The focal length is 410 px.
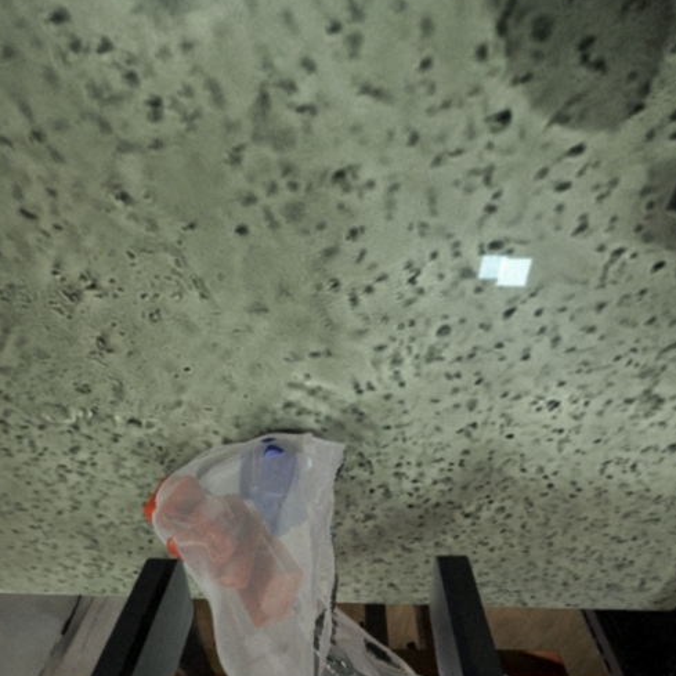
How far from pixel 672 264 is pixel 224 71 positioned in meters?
0.14

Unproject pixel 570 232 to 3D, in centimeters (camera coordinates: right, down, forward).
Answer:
(6.7, -3.0, 11.6)

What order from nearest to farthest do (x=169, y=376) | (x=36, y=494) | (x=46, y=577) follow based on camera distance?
(x=169, y=376) → (x=36, y=494) → (x=46, y=577)

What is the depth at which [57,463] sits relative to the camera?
17.4cm

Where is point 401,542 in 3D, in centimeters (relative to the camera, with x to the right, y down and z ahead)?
(3.2, 10.2, 20.3)

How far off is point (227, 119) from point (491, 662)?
5.09 inches

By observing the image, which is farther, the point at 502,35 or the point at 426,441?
the point at 426,441

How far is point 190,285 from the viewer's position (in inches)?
5.00

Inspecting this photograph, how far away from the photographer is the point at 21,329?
5.39 inches

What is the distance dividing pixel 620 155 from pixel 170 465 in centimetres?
18.9

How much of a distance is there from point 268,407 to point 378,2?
0.408 ft

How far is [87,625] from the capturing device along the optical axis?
1336 mm

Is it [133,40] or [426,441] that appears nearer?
[133,40]

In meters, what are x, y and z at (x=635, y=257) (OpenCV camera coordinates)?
(0.088, -0.024, 0.120)

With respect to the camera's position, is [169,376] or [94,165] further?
[169,376]

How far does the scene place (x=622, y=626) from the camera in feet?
0.93

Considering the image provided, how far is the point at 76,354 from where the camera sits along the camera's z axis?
142mm

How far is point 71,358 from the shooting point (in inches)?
5.64

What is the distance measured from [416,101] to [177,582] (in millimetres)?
126

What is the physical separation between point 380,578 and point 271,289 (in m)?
0.18

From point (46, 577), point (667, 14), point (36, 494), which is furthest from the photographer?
point (46, 577)

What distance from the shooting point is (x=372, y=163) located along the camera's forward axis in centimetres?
10.7

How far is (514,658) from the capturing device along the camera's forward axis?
52.5 cm
